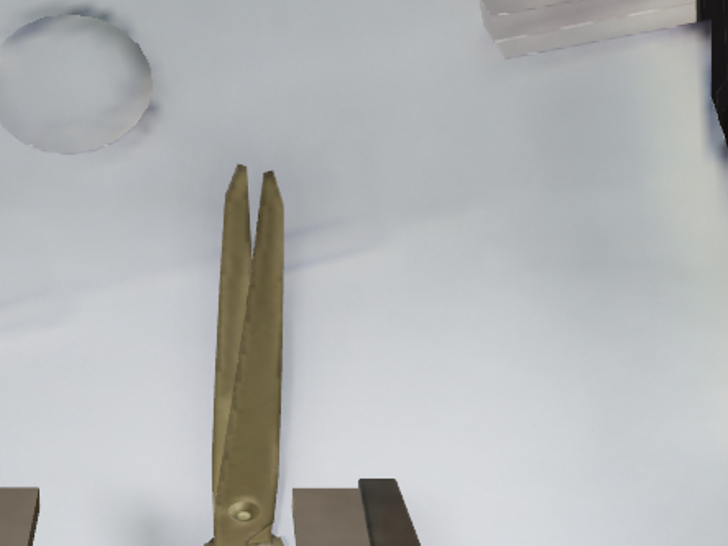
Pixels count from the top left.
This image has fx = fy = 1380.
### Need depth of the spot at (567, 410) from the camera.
Roughly 25.8 cm.

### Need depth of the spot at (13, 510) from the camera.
Roughly 14.8 cm.

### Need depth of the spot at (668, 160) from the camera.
Roughly 22.6 cm.

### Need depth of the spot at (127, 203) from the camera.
Roughly 22.0 cm.

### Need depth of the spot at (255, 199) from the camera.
Roughly 22.3 cm.

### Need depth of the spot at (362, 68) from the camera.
Roughly 21.0 cm.

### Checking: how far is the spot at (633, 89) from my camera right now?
Around 21.7 cm.

